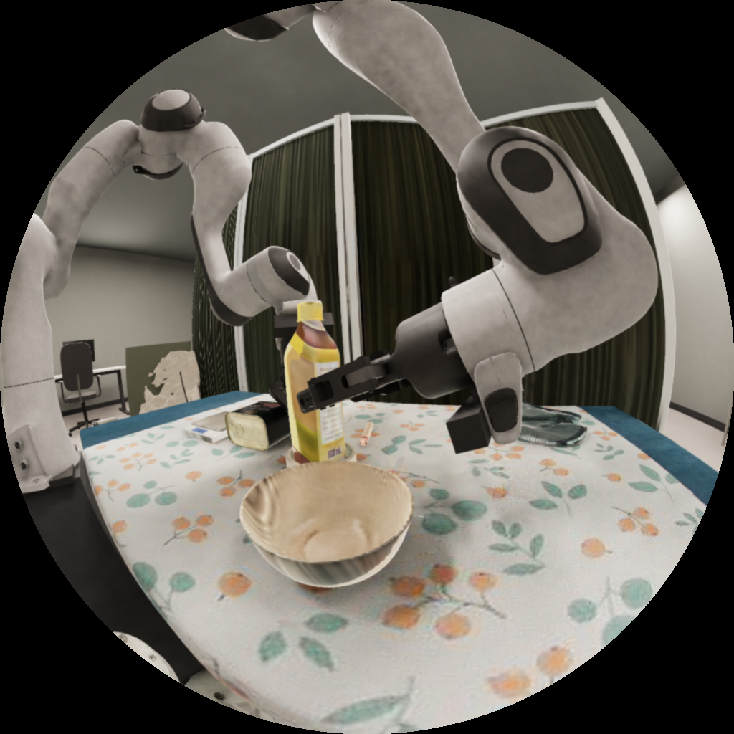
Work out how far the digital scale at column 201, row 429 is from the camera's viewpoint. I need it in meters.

Around 0.394 metres.

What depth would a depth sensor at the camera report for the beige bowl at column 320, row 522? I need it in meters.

Around 0.188 metres.

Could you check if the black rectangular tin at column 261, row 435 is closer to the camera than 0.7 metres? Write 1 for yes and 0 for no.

1

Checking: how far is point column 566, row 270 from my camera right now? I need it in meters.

Around 0.115 metres.

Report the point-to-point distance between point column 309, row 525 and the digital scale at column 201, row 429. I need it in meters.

Around 0.337 metres.

